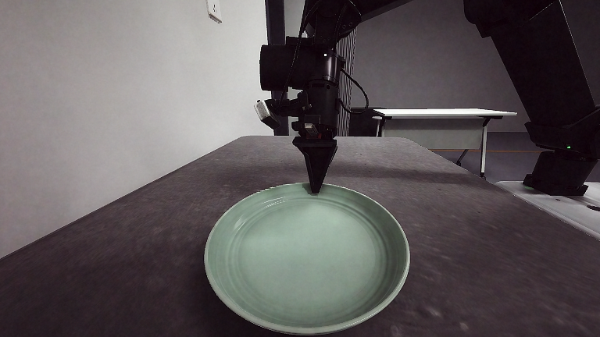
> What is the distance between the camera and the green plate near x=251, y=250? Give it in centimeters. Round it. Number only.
20
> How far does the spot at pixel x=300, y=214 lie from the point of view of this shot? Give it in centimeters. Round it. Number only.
26
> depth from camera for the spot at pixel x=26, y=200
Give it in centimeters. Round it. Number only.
26
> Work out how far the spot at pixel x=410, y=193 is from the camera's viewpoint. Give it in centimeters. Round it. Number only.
37
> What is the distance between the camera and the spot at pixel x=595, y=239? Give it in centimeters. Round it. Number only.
25
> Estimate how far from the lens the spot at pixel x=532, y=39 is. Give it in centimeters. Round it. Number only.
25
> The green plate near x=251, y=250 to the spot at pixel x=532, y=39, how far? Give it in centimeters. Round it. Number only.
46
